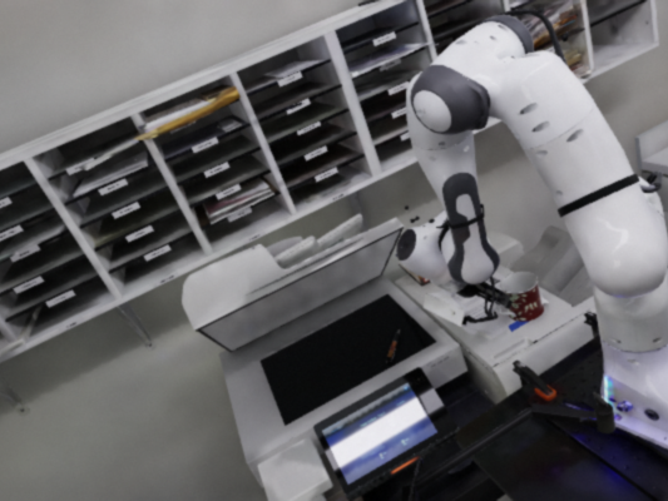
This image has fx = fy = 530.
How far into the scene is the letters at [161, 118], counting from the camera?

about 1.22 m

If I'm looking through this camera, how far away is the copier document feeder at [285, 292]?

about 1.29 m

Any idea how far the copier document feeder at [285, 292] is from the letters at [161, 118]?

about 0.50 m

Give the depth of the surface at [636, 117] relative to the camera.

about 2.07 m

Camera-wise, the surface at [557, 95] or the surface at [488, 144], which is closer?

the surface at [557, 95]

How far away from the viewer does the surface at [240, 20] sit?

about 1.50 m

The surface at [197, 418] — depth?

about 1.86 m

